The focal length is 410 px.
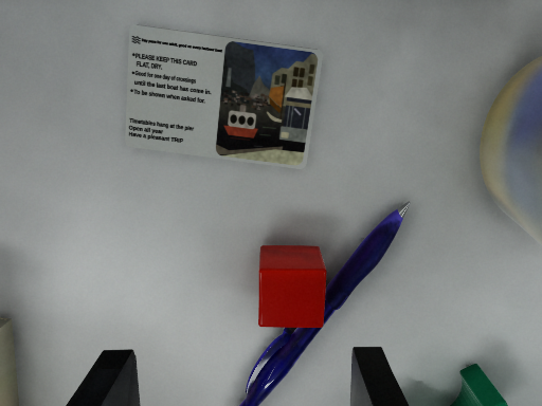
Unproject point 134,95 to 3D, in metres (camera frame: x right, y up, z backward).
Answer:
(-0.062, 0.049, -0.188)

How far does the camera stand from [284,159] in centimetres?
19.4

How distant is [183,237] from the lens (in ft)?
0.68

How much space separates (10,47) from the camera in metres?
0.18

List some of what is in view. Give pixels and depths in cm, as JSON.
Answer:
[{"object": "red cube", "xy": [290, 302], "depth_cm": 18.2}, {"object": "purple pen", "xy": [273, 360], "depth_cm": 21.6}, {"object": "small picture card", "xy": [259, 114], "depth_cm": 18.9}]

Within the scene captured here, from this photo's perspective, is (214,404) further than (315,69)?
Yes

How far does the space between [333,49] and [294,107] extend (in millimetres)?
30

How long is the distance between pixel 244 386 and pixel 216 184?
11.5cm

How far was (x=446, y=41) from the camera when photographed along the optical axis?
0.596 ft

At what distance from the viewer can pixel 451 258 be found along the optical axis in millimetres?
208

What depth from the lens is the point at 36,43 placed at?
18.4 cm

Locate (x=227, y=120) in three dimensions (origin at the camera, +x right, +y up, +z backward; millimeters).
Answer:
(-20, 38, -190)

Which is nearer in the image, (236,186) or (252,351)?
(236,186)

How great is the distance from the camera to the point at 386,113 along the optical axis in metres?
0.19

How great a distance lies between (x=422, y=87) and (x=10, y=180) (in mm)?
200

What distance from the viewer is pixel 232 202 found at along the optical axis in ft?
0.66

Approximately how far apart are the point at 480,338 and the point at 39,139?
0.24m

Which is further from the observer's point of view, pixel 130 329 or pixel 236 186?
pixel 130 329
